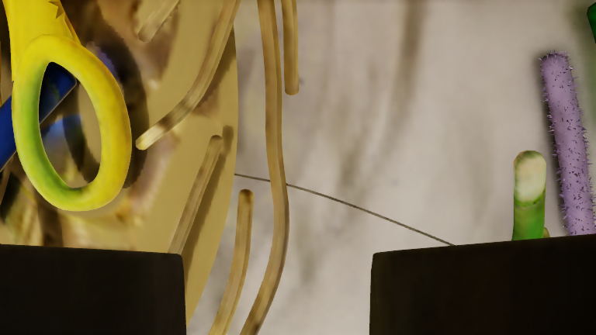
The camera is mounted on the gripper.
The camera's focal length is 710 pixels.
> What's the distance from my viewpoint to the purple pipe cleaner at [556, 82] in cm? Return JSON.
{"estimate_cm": 18.8}
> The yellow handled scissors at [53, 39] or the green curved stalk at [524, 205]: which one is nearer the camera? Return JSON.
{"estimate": "yellow handled scissors"}
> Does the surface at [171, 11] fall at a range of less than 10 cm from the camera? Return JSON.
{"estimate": false}
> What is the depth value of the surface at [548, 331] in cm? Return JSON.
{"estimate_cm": 2.9}
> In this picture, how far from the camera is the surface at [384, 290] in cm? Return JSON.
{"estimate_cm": 6.7}
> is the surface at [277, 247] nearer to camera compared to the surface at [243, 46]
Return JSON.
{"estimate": true}
